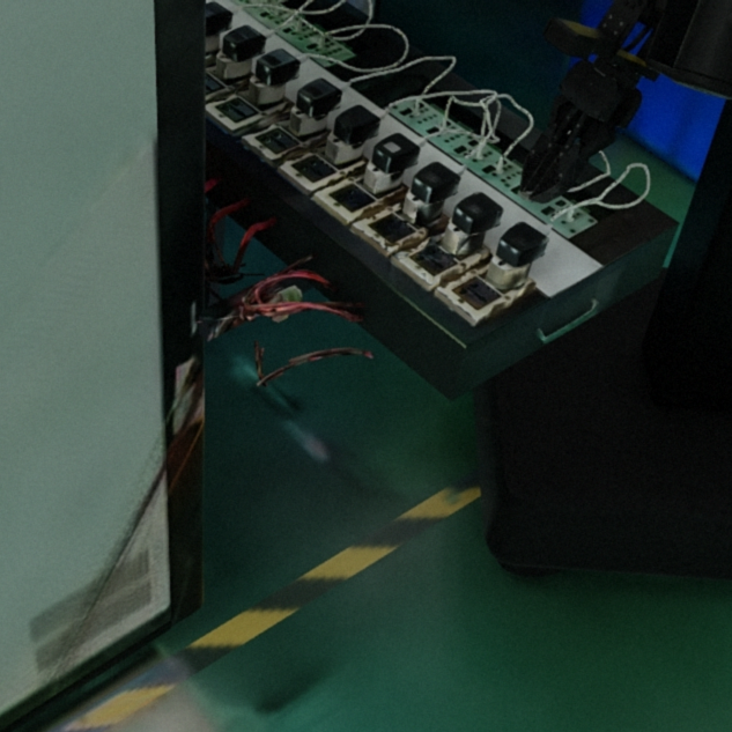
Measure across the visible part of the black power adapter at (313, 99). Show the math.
Real span ~ 5.8 cm
Edges: (296, 107), (338, 88)
Span in the image = sqrt((338 - 296)**2 + (107 - 88)**2) = 46 px
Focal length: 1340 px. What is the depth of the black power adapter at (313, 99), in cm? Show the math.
Distance = focal length * real span / span in the image = 1340 * 5.8 / 46 = 169.0 cm
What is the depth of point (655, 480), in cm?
202.0
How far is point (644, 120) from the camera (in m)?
3.00
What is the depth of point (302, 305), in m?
1.57
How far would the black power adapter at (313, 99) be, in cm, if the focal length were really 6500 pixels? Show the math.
Distance = focal length * real span / span in the image = 6500 * 5.8 / 46 = 819.6 cm
